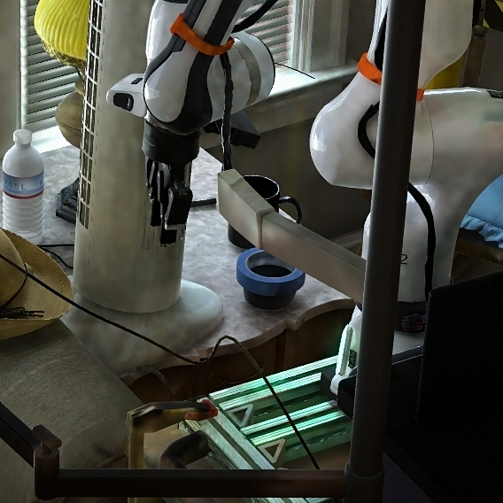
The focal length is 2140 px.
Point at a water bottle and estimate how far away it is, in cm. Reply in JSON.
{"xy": [23, 212], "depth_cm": 336.1}
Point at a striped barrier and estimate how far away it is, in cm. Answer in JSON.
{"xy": [498, 20], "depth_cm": 329.8}
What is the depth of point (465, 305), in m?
2.214
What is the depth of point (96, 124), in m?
2.992
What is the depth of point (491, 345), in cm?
226.8
